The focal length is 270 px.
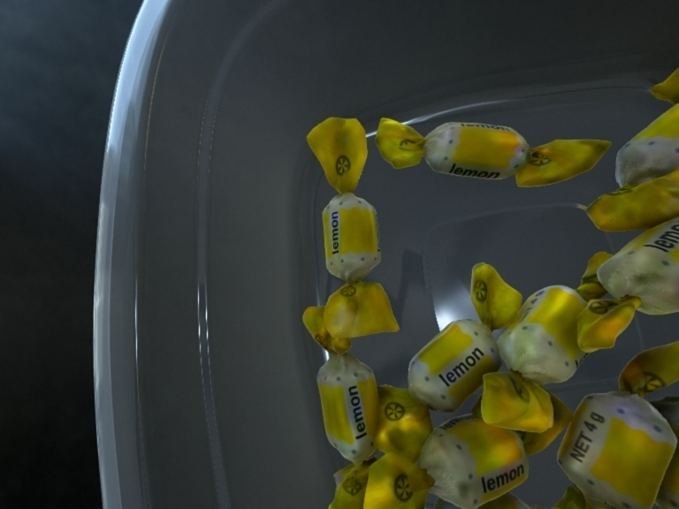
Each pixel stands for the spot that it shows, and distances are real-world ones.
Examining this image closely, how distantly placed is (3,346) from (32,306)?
20 millimetres

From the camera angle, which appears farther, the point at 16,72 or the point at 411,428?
the point at 16,72

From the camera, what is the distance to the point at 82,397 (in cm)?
9.3

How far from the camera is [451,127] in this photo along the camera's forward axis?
0.077 meters

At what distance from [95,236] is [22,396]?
2.68 inches

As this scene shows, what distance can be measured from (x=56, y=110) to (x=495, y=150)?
6.94 inches

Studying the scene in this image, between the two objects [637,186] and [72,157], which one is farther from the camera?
[72,157]

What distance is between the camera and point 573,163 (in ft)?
0.236

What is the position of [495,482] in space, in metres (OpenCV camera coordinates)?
(0.032, 0.048, 0.060)

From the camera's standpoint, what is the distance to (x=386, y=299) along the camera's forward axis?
7.3 centimetres

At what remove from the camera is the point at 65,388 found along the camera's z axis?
0.094 meters

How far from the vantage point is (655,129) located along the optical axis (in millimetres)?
75

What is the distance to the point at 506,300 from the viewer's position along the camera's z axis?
0.071 meters

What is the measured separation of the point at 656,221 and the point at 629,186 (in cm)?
1.3

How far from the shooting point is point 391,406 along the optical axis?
0.072 meters

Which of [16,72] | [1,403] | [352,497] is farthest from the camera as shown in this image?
[16,72]

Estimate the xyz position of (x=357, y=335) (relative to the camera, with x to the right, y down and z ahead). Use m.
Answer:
(0.004, 0.021, 0.071)
